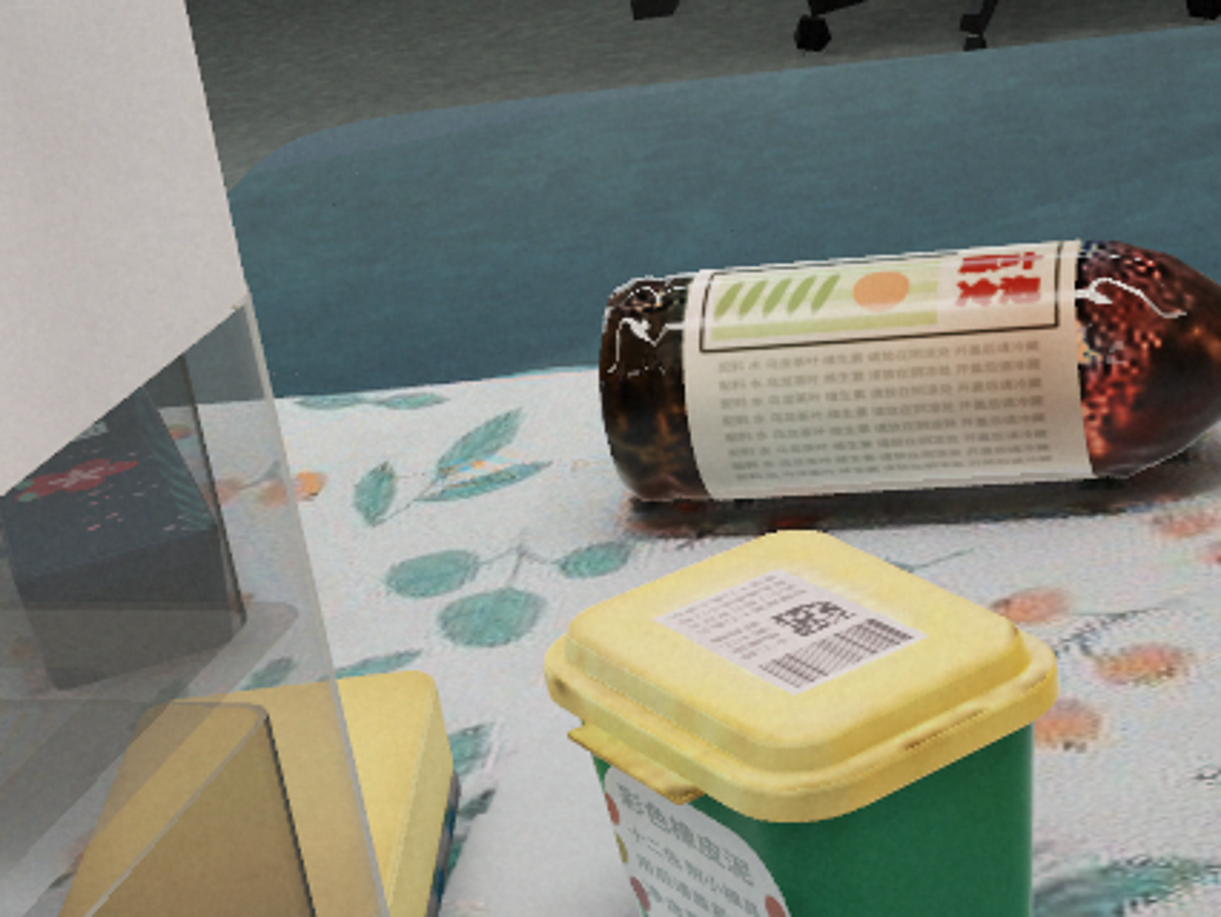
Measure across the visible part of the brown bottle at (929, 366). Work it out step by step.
Real size ≈ 6.4 cm
Edge pixels: (923, 252), (936, 486)
Size in the image = sqrt((936 - 923)^2 + (486 - 252)^2) = 234 px
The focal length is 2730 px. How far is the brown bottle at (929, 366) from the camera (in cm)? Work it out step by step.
Depth = focal length * real size / size in the image = 2730 * 6.4 / 234 = 74.7 cm
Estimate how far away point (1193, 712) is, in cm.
61.9
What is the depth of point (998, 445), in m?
0.725
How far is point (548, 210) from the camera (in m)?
1.076
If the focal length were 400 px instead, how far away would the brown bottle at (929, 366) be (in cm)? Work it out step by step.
Depth = focal length * real size / size in the image = 400 * 6.4 / 234 = 10.9 cm
